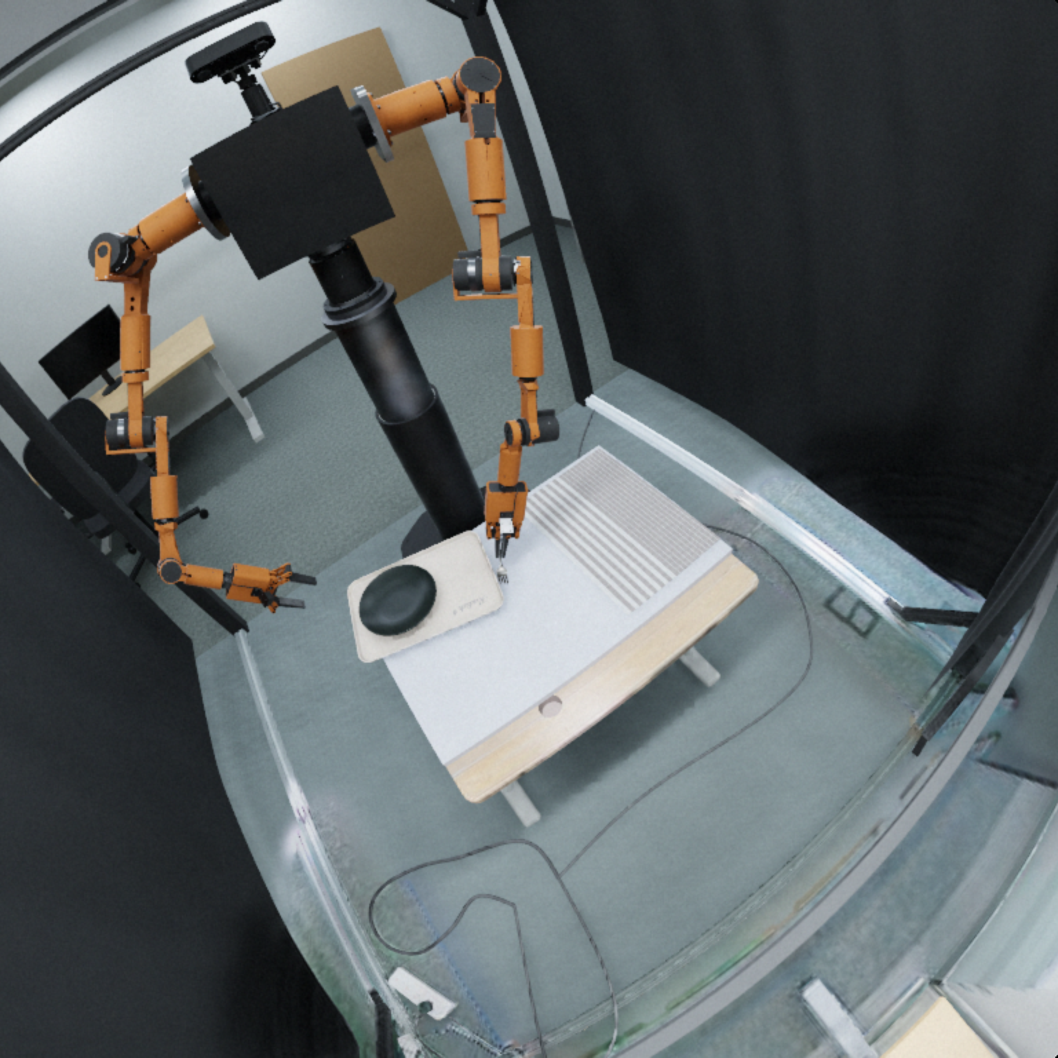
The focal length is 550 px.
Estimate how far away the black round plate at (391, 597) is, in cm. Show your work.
Real size ≈ 20.7 cm
Edge pixels: (367, 630), (426, 571)
Size in pixels = √((426 − 367)² + (630 − 571)²) = 83 px
Distance = focal length × real size ÷ size in pixels = 550 × 20.7 ÷ 83 = 137.2 cm
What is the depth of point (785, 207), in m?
1.106
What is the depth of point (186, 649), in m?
2.144
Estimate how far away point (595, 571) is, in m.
1.242
